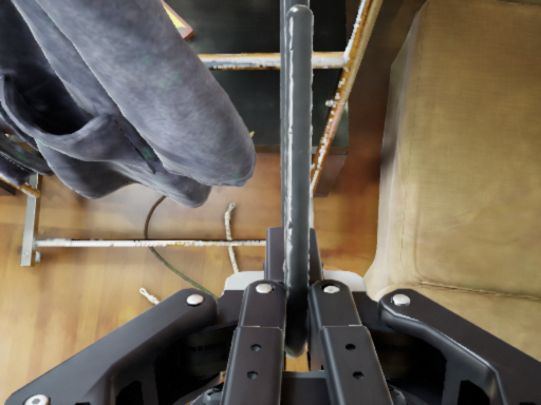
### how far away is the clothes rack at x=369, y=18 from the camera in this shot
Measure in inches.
25.0in from the camera.

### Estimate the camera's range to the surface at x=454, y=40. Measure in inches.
It's roughly 48.1in from the lens.

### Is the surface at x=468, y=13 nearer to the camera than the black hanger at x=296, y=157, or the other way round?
I'd say the black hanger at x=296, y=157.

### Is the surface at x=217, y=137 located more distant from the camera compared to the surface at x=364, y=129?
no

